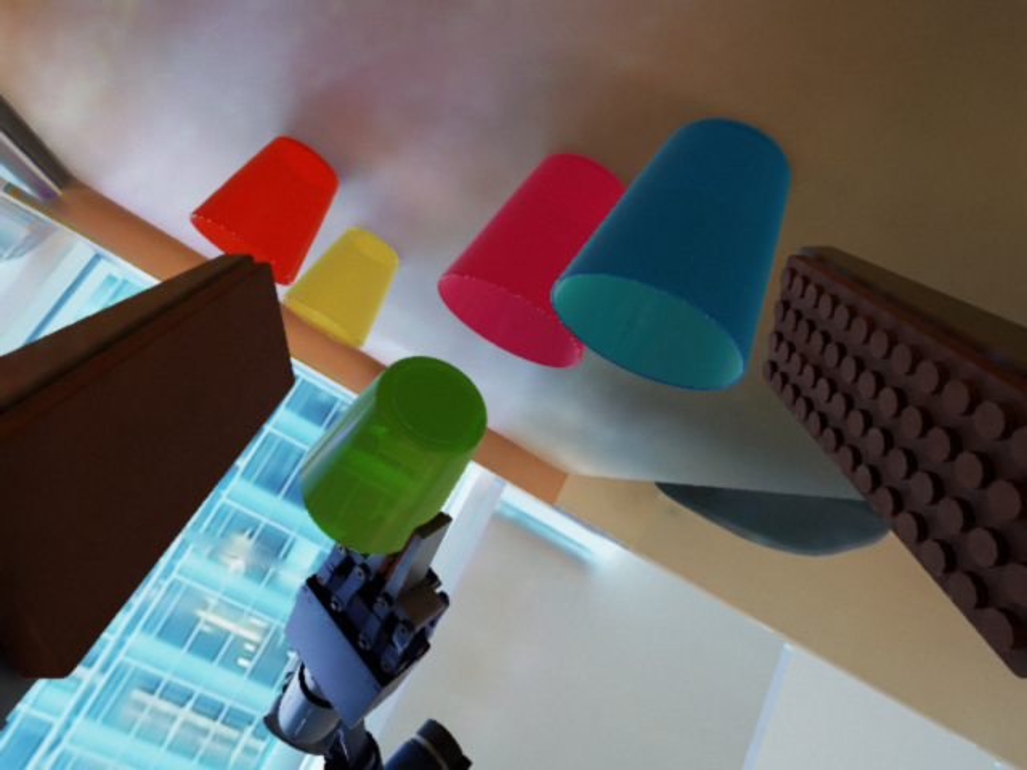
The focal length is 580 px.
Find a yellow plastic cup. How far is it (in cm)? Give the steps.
Location: (353, 265)
Edge pixels: (315, 261), (381, 305)
Apparent span = sqrt((381 - 315)**2 + (305 - 261)**2) = 79 px
Physical span ~ 6.4 cm
Distance = focal length * physical span / apparent span = 580 * 6.4 / 79 = 47.0 cm
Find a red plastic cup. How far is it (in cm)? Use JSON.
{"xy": [302, 185], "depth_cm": 39.8}
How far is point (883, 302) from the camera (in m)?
0.063
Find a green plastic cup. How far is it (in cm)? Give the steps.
Location: (350, 478)
Edge pixels: (322, 530), (471, 381)
Apparent span = sqrt((471 - 322)**2 + (530 - 381)**2) = 211 px
Physical span ~ 10.4 cm
Distance = focal length * physical span / apparent span = 580 * 10.4 / 211 = 28.6 cm
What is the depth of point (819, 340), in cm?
7.3
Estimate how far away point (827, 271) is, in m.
0.074
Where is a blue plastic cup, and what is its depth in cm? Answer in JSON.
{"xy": [644, 281], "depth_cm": 18.3}
